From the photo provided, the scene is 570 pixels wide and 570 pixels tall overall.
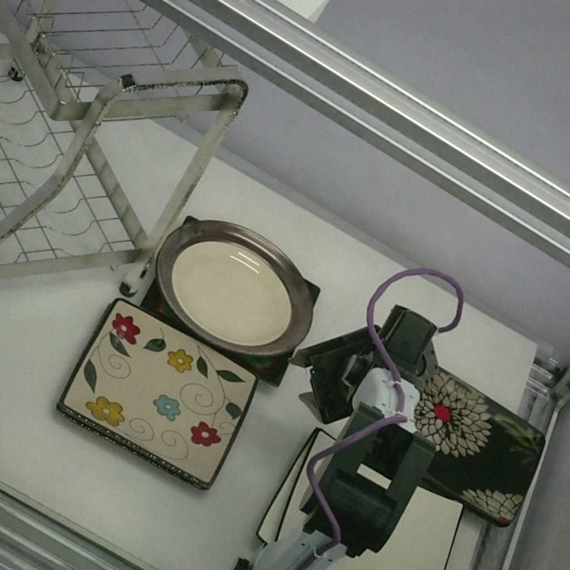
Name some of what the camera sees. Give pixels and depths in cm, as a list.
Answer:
- silver metal dish rack (68,109): 235.7 cm
- beige square plate (191,410): 261.8 cm
- round cream plate (195,266): 277.9 cm

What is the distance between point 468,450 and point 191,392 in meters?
0.399

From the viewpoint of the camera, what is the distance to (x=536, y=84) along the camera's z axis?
2.769 m

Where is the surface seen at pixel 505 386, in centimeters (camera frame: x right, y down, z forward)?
(30.7, 14.1, 292.6)

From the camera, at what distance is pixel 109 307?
265.6 centimetres

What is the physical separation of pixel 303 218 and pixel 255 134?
13.5 centimetres

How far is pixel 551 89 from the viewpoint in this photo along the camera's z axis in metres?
2.766

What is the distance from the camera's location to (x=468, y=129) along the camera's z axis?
156.6cm

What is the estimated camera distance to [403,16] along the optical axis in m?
2.770

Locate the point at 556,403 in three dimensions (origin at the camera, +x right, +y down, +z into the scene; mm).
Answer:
(393, 172, 3045)

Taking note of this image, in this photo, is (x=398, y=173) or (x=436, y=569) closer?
(x=436, y=569)

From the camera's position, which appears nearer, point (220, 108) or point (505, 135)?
point (220, 108)

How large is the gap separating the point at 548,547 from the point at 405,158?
3.961ft

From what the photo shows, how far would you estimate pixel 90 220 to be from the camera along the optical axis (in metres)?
2.785

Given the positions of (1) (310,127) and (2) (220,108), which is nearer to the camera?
(2) (220,108)

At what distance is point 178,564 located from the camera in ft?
8.144

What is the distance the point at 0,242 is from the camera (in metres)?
2.475

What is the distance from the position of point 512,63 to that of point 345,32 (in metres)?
0.230
